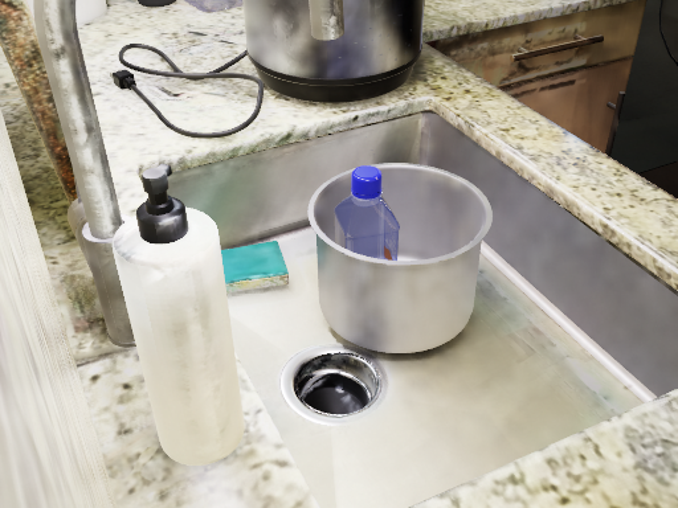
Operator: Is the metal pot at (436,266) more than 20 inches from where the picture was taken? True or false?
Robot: True.
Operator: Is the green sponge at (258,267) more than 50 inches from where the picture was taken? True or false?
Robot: False.
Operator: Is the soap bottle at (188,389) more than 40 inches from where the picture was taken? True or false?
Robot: False.
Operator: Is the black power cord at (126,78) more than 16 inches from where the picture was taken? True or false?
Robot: True.
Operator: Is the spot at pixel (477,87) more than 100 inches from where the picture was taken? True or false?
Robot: False.
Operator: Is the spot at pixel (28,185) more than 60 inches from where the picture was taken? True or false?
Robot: False.
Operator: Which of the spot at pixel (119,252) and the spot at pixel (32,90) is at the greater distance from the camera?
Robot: The spot at pixel (32,90).
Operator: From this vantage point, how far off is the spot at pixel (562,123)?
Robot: 57.6 inches.
